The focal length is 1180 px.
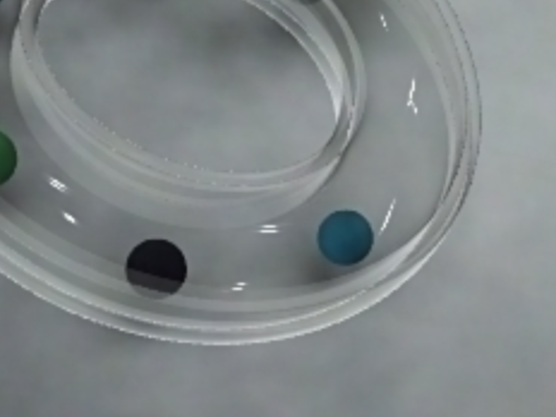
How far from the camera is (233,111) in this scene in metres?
0.177

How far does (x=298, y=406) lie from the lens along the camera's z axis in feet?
0.500

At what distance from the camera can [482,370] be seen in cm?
16.5

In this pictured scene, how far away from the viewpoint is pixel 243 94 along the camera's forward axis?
18.0cm

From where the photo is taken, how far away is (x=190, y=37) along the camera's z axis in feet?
0.600

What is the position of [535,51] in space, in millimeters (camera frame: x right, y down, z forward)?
(45, -27, 206)

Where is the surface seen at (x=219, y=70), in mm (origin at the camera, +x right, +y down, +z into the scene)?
(-9, -21, 181)

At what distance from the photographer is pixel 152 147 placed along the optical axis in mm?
169

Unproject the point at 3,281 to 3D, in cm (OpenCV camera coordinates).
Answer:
(-3.5, 0.9, 15.0)

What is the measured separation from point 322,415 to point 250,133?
46 mm

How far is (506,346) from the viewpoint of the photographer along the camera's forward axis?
16.8cm

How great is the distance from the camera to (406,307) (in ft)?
0.547

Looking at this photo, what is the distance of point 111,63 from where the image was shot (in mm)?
175
